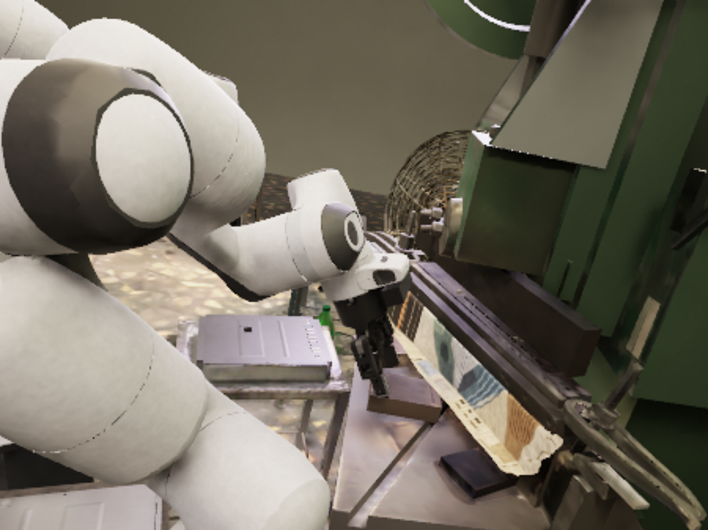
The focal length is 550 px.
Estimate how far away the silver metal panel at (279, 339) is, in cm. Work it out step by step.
Actual size ≈ 29.9 cm
Endpoints: (198, 338), (325, 341)
Size in pixels = √((325 - 198)² + (341 - 338)²) = 127 px
Depth = focal length × actual size / size in pixels = 550 × 29.9 / 127 = 129.5 cm
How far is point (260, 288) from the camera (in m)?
0.687
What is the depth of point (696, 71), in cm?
65.3
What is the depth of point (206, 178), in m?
0.431
